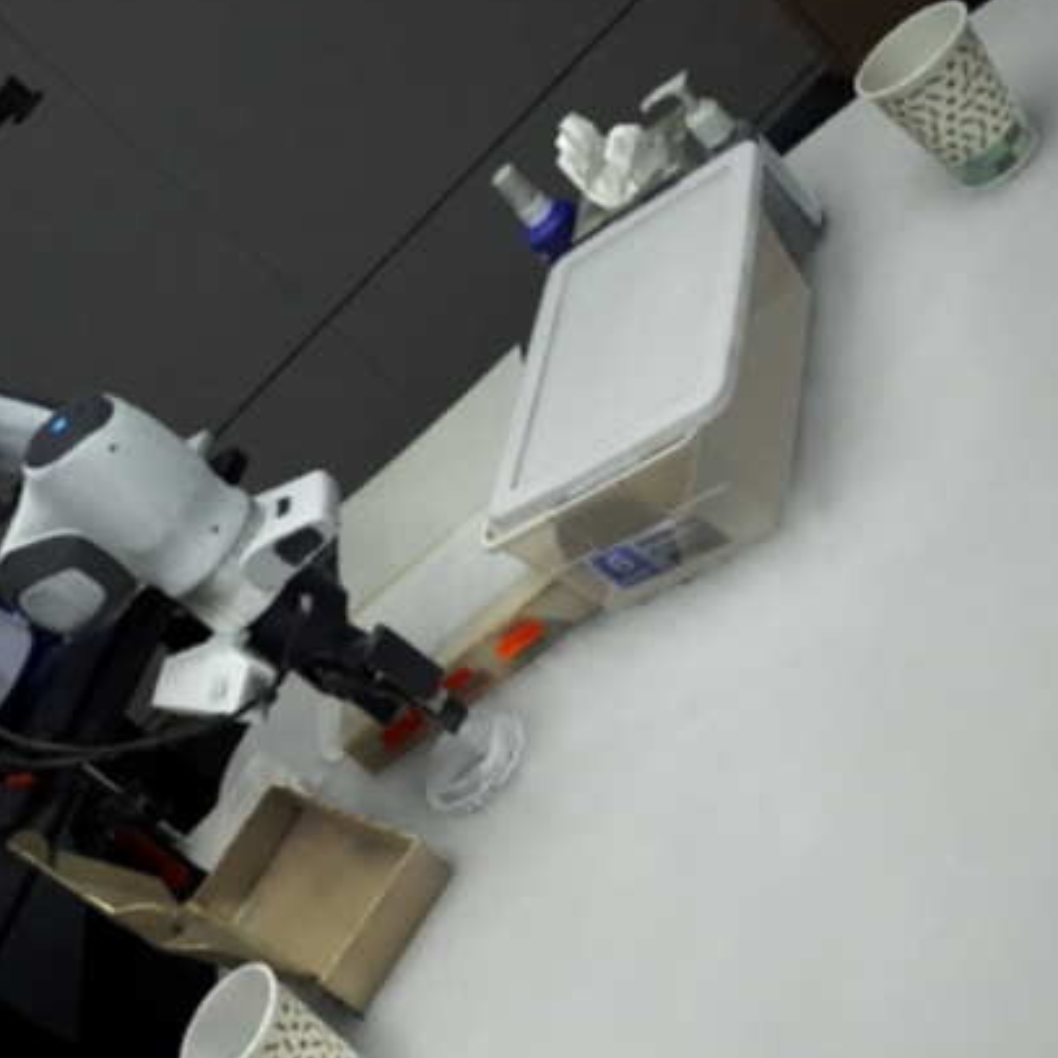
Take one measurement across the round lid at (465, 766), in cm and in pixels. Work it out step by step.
Actual size ~ 9.0 cm
Endpoints: (433, 808), (509, 712)
Size in pixels = sqrt((509 - 433)**2 + (808 - 712)**2) = 122 px
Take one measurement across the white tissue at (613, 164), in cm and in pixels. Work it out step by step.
Actual size ~ 7.1 cm
Endpoints: (561, 154), (647, 171)
Size in pixels = sqrt((647 - 561)**2 + (171 - 154)**2) = 88 px
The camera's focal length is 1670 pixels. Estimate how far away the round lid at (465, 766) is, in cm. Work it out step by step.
Distance from the camera = focal length * actual size / size in pixels = 1670 * 9.0 / 122 = 123.2 cm
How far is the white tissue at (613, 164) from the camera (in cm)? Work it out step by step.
Distance from the camera = focal length * actual size / size in pixels = 1670 * 7.1 / 88 = 134.7 cm
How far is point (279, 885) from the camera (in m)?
1.351
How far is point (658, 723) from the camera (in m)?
1.106
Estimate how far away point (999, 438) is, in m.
1.025
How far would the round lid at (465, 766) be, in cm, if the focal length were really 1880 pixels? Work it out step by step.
Distance from the camera = focal length * actual size / size in pixels = 1880 * 9.0 / 122 = 138.7 cm
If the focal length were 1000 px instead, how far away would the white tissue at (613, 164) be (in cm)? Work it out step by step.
Distance from the camera = focal length * actual size / size in pixels = 1000 * 7.1 / 88 = 80.7 cm
